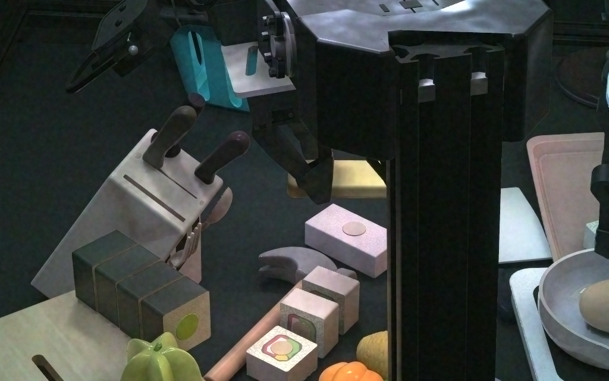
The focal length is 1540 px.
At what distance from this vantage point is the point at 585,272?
1.12 metres

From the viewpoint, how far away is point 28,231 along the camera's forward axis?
1.25 metres

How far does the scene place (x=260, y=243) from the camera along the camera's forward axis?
48.64 inches

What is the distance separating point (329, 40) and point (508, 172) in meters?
0.78

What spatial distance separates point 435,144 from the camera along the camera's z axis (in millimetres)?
567

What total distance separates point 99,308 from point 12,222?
0.994 feet

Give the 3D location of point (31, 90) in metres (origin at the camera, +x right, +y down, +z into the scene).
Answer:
(-0.254, -0.093, 1.435)

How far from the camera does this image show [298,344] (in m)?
1.10

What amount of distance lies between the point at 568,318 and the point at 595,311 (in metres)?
0.03

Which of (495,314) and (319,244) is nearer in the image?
(495,314)

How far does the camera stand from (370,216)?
1.27 meters

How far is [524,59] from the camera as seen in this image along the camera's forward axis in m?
0.56

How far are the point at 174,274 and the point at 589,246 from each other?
40.3 centimetres

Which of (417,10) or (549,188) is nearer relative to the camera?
(417,10)

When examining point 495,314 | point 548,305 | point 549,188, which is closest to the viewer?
point 495,314

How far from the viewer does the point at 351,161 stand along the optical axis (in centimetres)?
100.6

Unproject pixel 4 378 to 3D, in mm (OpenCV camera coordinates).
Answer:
(-182, 114, 934)
